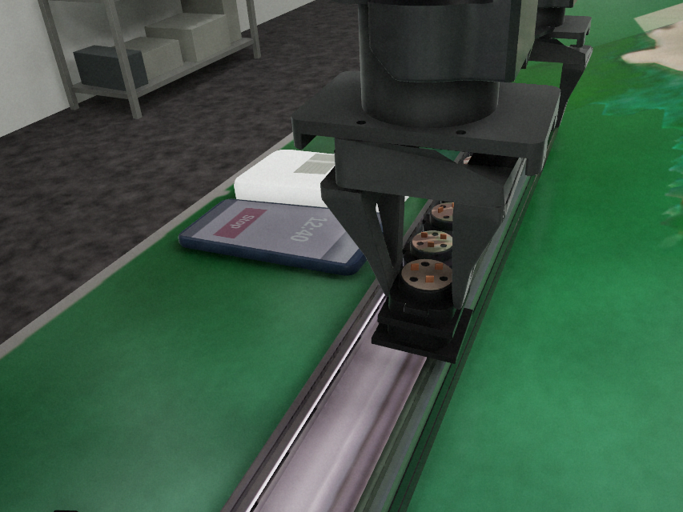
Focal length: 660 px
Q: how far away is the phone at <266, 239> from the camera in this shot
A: Approximately 20.9 inches.
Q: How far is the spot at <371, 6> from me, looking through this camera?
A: It's 9.1 inches away.
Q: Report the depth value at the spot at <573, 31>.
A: 23.4 inches, roughly.
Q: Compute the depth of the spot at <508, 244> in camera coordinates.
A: 19.6 inches or so.
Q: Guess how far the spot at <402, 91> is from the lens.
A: It's about 9.8 inches away.
